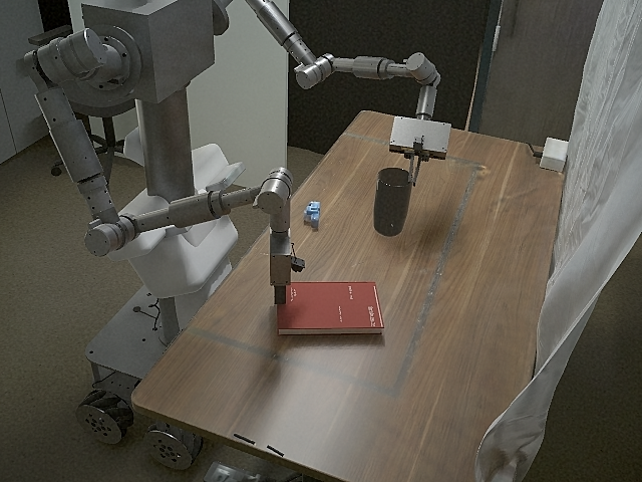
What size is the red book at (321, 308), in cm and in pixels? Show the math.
Physical size ≈ 23.5 cm
Endpoints: (277, 309), (380, 308)
Size in the image = √((380 - 277)² + (309 - 308)²) = 103 px
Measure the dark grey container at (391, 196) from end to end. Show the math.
Physical size ≈ 18.5 cm
Endpoints: (388, 236), (396, 167)
Size in the image = √((396 - 388)² + (236 - 167)²) = 69 px
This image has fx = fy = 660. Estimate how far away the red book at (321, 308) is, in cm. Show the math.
Distance from the camera = focal length × physical size / size in the image = 660 × 23.5 / 103 = 150.6 cm
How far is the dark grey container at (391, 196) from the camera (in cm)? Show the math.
Distance from the camera = focal length × physical size / size in the image = 660 × 18.5 / 69 = 177.0 cm
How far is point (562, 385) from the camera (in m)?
2.54
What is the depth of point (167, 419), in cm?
128.9
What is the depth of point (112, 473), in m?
2.15
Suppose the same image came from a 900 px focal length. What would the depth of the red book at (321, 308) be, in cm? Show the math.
Distance from the camera = focal length × physical size / size in the image = 900 × 23.5 / 103 = 205.3 cm
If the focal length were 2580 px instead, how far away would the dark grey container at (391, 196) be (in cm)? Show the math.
Distance from the camera = focal length × physical size / size in the image = 2580 × 18.5 / 69 = 691.7 cm
